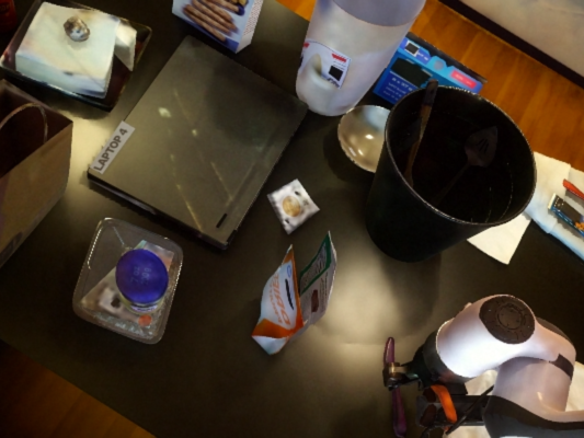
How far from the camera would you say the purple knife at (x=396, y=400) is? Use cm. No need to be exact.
120 centimetres.
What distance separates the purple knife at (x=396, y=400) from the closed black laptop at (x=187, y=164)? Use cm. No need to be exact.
58 centimetres.
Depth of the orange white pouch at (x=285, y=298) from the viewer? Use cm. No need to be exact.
109 centimetres.
